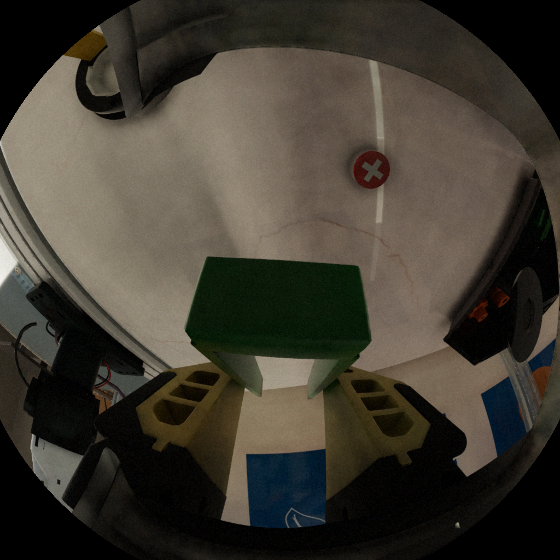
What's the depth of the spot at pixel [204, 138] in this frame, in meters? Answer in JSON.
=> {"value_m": 0.088}
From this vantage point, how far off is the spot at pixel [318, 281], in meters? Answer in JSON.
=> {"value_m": 0.034}
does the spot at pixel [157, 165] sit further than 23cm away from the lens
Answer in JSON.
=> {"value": false}
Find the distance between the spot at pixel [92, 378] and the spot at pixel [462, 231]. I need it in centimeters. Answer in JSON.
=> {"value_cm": 41.1}
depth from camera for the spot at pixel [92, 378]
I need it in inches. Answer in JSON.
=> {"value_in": 6.6}
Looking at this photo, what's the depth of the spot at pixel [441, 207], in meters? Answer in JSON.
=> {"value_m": 0.121}
